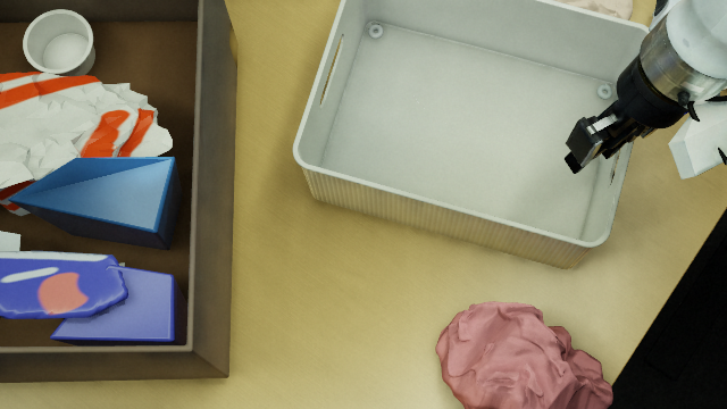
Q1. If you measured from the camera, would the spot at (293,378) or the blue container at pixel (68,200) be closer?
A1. the blue container at pixel (68,200)

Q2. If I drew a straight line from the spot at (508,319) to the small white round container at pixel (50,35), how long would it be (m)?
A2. 0.69 m

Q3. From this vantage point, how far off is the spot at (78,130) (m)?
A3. 1.15 m

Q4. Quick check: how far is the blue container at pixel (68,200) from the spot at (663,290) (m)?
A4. 0.74 m

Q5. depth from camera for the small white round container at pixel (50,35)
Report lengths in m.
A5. 1.32 m

